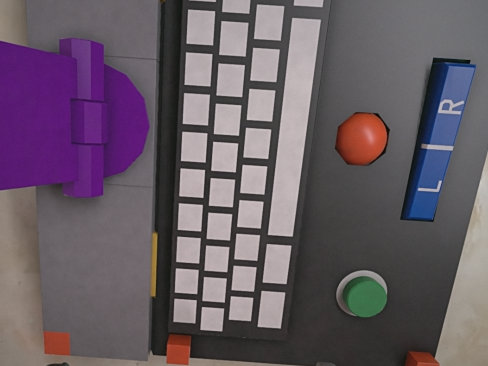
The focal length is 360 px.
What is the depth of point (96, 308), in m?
0.160
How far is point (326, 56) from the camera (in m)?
0.136
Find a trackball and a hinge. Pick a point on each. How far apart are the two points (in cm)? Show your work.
Trackball: at (363, 144), depth: about 13.9 cm
Hinge: at (93, 118), depth: about 12.4 cm
Difference across the image: about 9.8 cm
Depth difference = 13.9 - 12.4 = 1.5 cm
Straight-line distance = sqrt(difference across the image^2 + depth difference^2) = sqrt(9.8^2 + 1.5^2) = 9.9 cm
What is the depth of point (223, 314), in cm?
15.7
